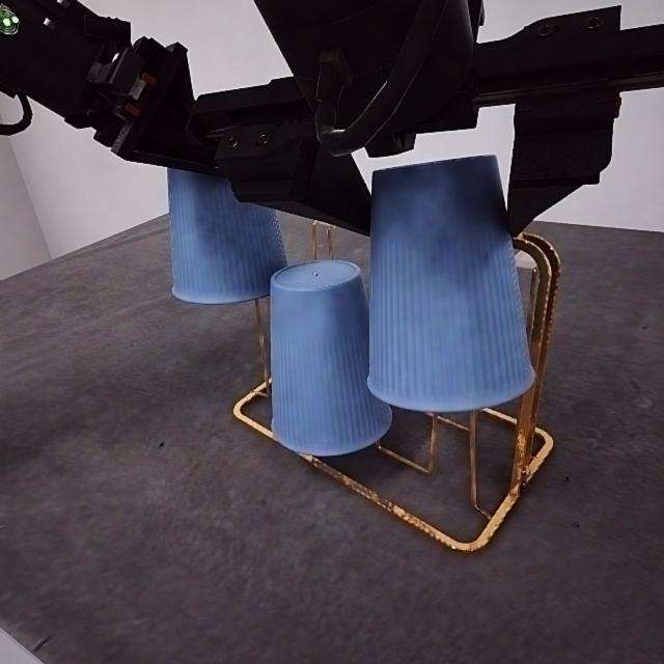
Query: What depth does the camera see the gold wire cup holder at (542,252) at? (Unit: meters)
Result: 0.268 m.
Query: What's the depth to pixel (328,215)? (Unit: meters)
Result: 0.232 m.
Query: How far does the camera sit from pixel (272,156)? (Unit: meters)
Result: 0.200 m.
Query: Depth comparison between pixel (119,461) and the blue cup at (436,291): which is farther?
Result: Pixel (119,461).
